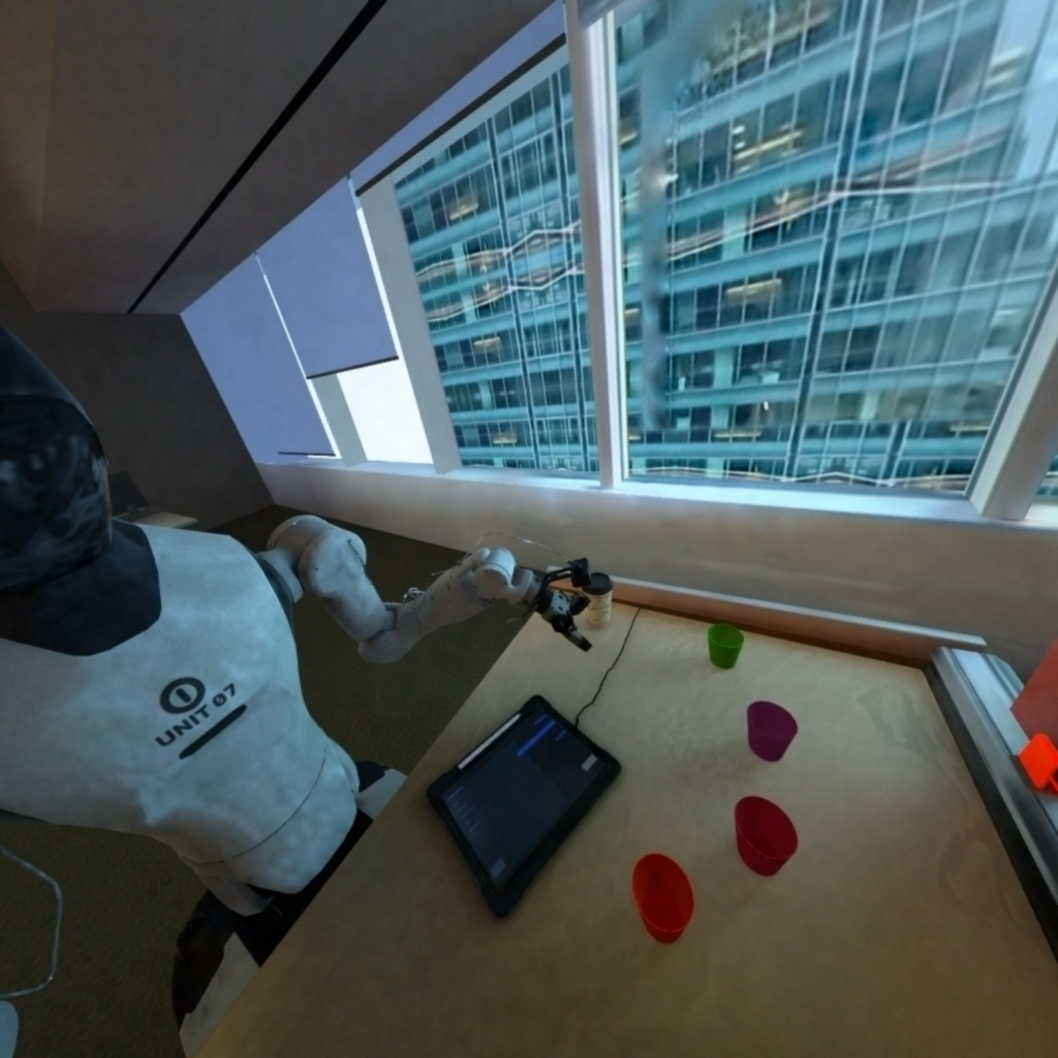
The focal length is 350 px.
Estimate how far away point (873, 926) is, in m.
0.48
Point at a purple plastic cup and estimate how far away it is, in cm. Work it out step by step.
Position in the image: (764, 716)
Edges: (753, 751), (780, 706)
Size in the image = sqrt((780 - 753)^2 + (751 - 706)^2) = 52 px
Actual size ≈ 10.2 cm
Depth = focal length * actual size / size in the image = 350 * 10.2 / 52 = 68.7 cm
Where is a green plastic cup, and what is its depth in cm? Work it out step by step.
Position in the image: (732, 644)
Edges: (726, 624), (726, 669)
Size in the image = 669 - 624 = 45 px
Actual size ≈ 10.8 cm
Depth = focal length * actual size / size in the image = 350 * 10.8 / 45 = 84.0 cm
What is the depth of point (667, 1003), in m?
0.45
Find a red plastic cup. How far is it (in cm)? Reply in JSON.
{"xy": [664, 897], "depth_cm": 53.4}
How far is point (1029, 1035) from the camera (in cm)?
39.5
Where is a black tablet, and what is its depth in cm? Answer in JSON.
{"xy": [509, 821], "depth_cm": 63.9}
